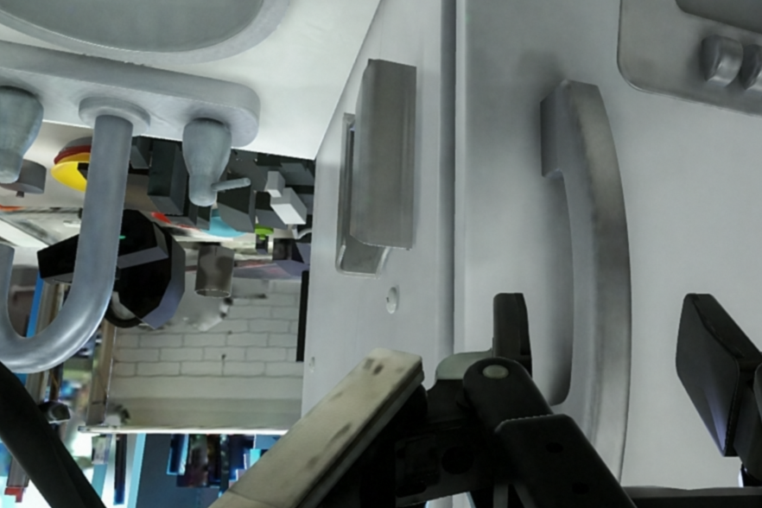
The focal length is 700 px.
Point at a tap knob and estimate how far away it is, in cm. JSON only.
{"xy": [198, 150], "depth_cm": 39.9}
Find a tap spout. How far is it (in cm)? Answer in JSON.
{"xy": [104, 168], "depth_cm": 38.2}
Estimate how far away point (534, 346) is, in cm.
20.5
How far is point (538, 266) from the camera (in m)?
0.212
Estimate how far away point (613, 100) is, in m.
0.237
